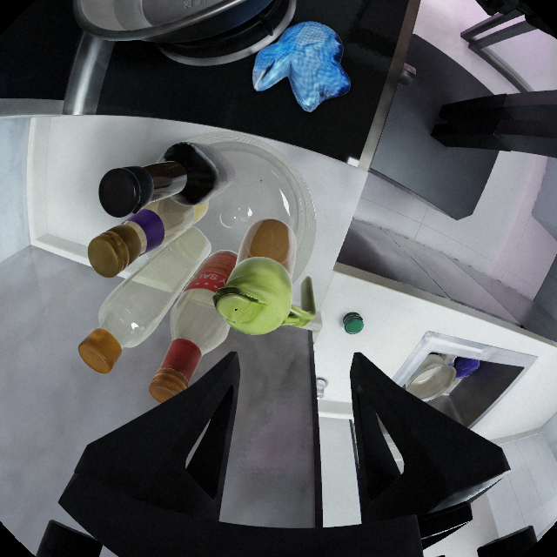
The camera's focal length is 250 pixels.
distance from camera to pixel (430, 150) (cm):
73.9
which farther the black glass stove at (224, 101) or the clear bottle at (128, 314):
black glass stove
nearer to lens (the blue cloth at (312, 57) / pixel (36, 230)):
blue cloth at (312, 57)
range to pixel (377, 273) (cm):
50.1
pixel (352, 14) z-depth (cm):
20.9
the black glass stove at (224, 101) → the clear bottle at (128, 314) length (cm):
29.6
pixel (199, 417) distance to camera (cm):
6.2
